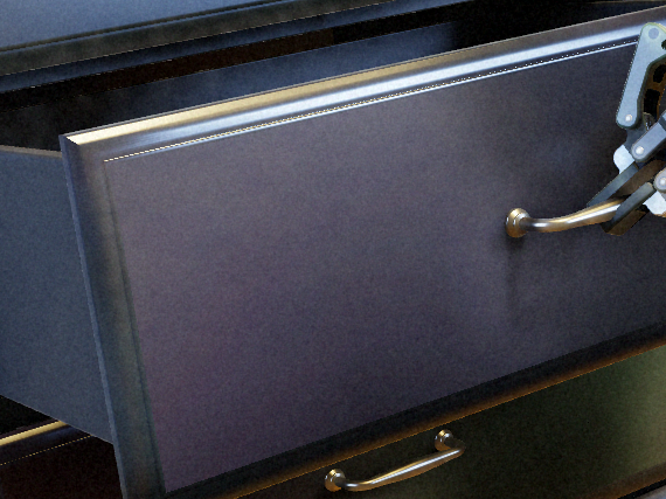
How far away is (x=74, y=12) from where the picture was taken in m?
1.025

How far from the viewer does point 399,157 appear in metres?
0.874

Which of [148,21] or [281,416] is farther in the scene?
[148,21]

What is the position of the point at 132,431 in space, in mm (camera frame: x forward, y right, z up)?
(806, -97, -88)

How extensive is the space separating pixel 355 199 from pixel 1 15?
276 millimetres

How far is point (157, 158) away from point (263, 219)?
67 mm

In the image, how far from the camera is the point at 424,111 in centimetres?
88.0

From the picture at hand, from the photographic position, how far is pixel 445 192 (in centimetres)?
89.3

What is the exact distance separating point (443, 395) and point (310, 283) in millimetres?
109

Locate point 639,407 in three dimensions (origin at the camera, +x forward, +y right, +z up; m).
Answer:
(1.318, 0.241, -0.124)

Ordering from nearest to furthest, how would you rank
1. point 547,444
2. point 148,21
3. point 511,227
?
point 511,227
point 148,21
point 547,444

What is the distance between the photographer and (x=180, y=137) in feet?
2.636

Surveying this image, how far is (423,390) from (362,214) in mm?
105

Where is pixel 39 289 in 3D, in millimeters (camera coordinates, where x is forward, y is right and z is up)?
(903, -159, -21)

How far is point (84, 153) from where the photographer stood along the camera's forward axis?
2.553 feet

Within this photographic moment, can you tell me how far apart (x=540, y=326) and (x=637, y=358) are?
39.5cm

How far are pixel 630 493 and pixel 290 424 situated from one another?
0.562 meters

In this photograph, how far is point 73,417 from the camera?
90.6 cm

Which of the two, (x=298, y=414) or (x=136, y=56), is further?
(x=136, y=56)

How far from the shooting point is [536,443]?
4.142ft

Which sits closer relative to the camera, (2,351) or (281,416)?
(281,416)

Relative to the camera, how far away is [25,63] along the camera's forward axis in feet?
3.326

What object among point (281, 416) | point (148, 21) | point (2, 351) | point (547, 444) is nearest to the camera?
point (281, 416)
